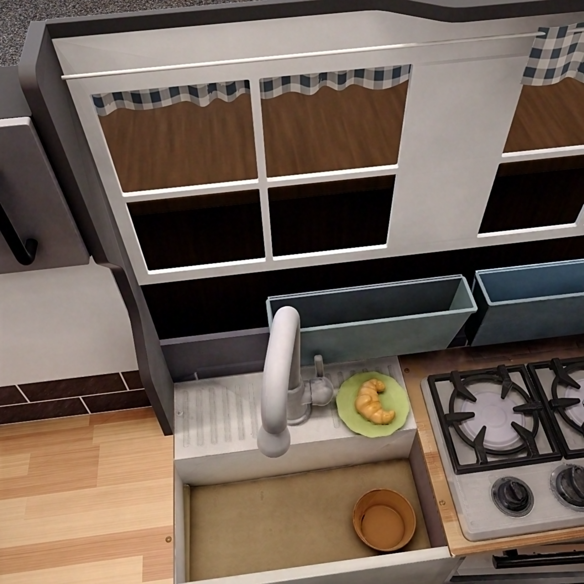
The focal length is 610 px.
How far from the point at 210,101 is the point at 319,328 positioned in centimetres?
29.2

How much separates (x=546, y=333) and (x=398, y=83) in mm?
443

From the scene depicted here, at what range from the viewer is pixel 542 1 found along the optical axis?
0.451m

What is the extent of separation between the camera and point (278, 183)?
23.54 inches

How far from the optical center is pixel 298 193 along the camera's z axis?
0.784 m

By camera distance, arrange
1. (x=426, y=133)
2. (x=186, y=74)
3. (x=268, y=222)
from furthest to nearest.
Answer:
(x=268, y=222)
(x=426, y=133)
(x=186, y=74)

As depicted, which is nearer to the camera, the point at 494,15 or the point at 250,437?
the point at 494,15

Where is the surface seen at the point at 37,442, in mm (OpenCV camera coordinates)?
(-336, 199, 810)

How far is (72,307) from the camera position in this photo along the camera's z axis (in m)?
0.653

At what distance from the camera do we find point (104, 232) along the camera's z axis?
1.824 ft

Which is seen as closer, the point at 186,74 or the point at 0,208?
the point at 0,208

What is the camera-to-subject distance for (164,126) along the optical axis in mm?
854

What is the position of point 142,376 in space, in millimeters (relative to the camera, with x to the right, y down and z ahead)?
(-172, 97, 703)

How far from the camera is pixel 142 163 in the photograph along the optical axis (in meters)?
0.807

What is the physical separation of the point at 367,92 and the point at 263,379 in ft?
1.643

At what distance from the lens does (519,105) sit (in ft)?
2.828

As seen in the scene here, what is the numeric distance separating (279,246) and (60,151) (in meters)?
0.451
